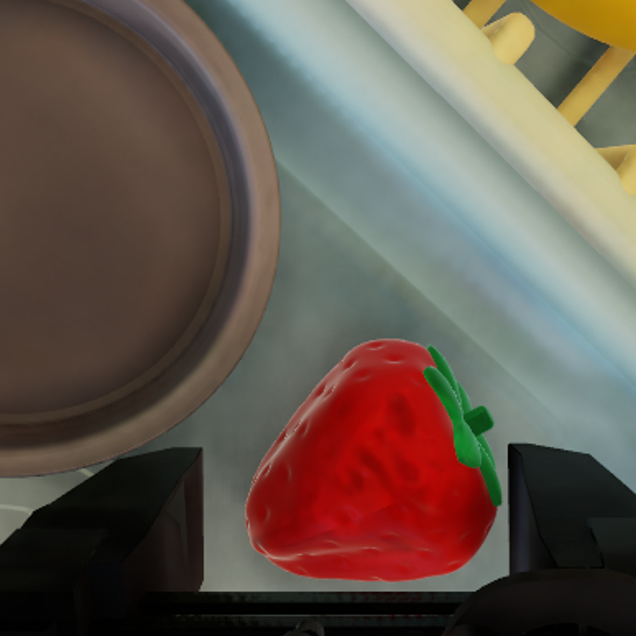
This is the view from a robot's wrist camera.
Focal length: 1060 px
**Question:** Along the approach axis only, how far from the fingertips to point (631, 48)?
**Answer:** 0.9 in

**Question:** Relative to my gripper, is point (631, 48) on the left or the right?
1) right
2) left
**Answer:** 1

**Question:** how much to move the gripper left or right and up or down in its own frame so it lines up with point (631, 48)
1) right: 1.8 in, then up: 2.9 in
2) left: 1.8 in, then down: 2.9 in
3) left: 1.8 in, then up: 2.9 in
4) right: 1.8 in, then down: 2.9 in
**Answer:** 1

